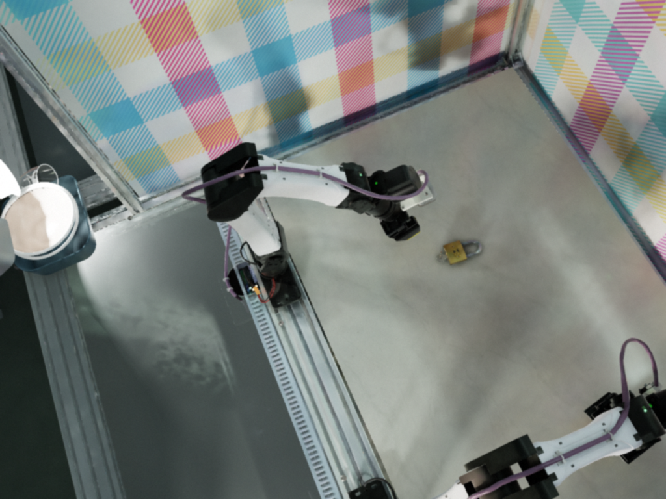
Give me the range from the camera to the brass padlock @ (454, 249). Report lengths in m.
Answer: 1.47 metres.
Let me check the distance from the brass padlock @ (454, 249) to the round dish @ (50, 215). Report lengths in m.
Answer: 0.93 metres.
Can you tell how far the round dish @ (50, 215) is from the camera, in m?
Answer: 1.54 metres.
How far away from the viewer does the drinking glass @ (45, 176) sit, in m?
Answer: 1.58 metres.
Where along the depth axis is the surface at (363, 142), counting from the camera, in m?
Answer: 1.62 metres.
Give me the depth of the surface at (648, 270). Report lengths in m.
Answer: 1.43 metres.
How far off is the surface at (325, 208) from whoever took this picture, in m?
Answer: 1.56 metres.
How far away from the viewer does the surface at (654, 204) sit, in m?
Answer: 1.39 metres.
